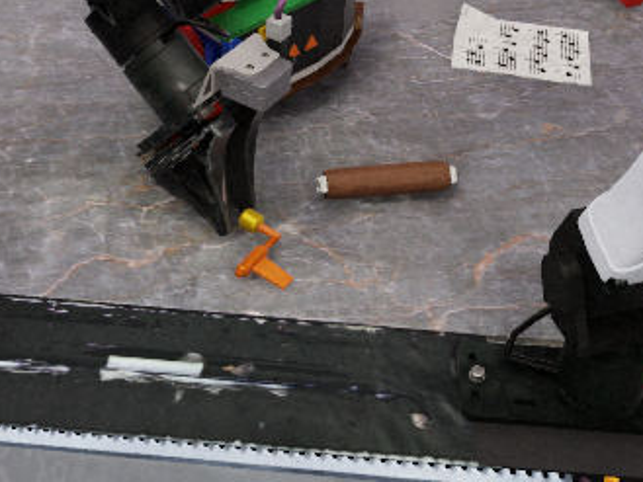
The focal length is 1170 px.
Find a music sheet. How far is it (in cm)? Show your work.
Location: (485, 45)
Edges: (455, 35), (590, 54)
Span in pixels = √((590 - 455)² + (54 - 35)²) = 136 px
Physical span ≈ 14.0 cm
Distance = focal length · physical span / span in pixels = 1170 · 14.0 / 136 = 120.4 cm
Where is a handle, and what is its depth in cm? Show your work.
Location: (370, 180)
Edges: (317, 185), (454, 174)
Span in pixels = √((454 - 317)² + (185 - 174)²) = 137 px
Physical span ≈ 12.1 cm
Distance = focal length · physical span / span in pixels = 1170 · 12.1 / 137 = 103.3 cm
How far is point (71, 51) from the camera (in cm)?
117.0
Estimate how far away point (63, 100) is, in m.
1.105
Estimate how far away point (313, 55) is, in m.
1.092
